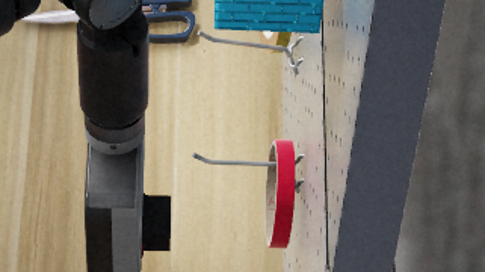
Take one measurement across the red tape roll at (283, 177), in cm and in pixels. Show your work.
True size ≈ 8.6 cm
Edge pixels: (277, 247), (282, 139)
Size in pixels = √((282 - 277)² + (247 - 139)²) = 108 px
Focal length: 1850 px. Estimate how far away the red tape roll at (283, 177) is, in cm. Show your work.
Depth = focal length · true size / size in pixels = 1850 · 8.6 / 108 = 147.3 cm
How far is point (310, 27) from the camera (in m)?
1.205
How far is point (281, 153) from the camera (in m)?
1.449
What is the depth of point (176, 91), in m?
1.810
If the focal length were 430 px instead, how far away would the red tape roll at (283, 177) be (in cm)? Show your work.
Depth = focal length · true size / size in pixels = 430 · 8.6 / 108 = 34.2 cm
